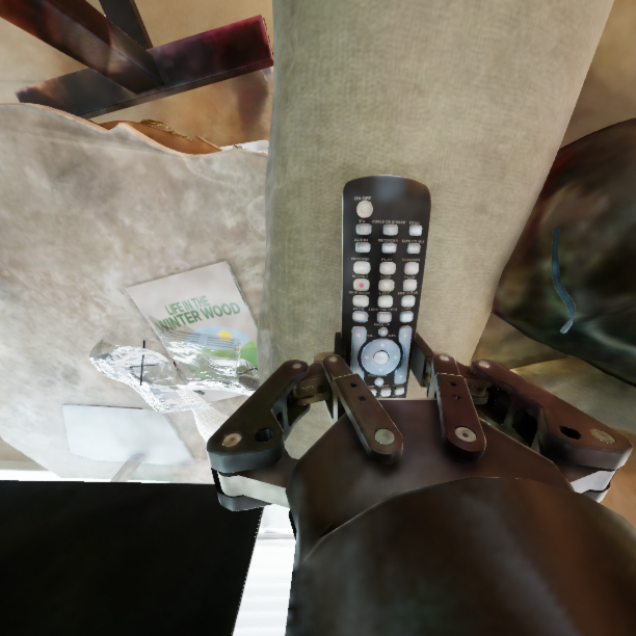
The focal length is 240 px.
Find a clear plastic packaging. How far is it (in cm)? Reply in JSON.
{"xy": [161, 379], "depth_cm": 35.5}
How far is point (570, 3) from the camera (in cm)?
14.8
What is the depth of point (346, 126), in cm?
16.4
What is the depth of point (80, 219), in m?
0.301
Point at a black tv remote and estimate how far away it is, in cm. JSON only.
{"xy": [379, 319], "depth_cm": 14.3}
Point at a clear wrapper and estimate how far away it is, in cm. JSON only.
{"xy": [207, 349], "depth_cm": 32.5}
